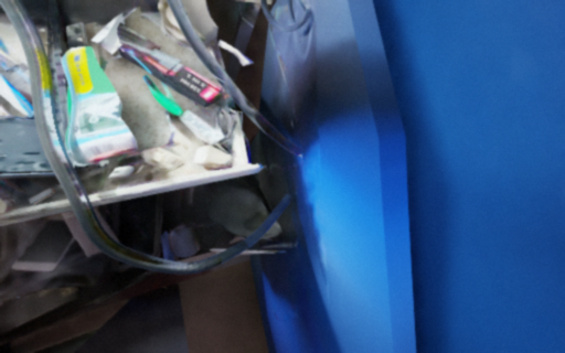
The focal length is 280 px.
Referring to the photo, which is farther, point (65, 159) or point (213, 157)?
point (213, 157)

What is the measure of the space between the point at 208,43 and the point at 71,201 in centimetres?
20.9

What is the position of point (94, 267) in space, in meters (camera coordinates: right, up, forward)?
(-0.366, -0.177, 0.535)

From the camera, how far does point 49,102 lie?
0.207 metres

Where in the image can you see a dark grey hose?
[36,60]

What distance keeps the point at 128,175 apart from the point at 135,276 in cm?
53.2

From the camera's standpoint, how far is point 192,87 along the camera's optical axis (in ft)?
0.916

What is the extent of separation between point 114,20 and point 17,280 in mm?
486

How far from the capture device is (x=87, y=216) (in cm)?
22.2

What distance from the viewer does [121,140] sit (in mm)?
230

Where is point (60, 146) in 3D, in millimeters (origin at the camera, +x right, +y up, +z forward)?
(-169, 23, 210)

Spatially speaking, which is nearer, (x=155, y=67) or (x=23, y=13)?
(x=23, y=13)

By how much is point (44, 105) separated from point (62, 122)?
35 millimetres

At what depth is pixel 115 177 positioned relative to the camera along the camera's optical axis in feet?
0.782

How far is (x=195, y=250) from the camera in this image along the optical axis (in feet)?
1.837

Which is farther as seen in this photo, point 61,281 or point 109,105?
point 61,281

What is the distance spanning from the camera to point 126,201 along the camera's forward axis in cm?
72.0

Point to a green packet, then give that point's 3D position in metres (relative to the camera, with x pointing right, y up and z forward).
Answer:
(99, 109), at (-0.150, 0.055, 0.226)

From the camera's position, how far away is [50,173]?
221 millimetres
